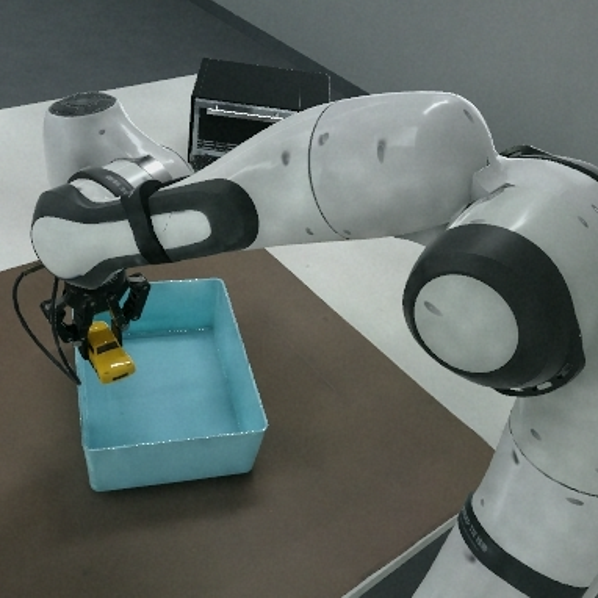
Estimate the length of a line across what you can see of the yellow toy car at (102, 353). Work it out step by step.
Real span ≈ 4.5 cm
Edges: (89, 361), (120, 344)
Apparent span = √((120 - 89)² + (361 - 344)²) = 35 px
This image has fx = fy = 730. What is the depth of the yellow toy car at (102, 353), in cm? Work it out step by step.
Distance = focal length · real span / apparent span = 730 · 4.5 / 35 = 93.9 cm
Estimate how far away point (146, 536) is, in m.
0.931
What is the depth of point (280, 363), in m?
1.199
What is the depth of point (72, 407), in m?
1.076
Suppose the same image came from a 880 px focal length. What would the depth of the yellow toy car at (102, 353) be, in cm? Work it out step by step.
Distance = focal length · real span / apparent span = 880 · 4.5 / 35 = 113.1 cm
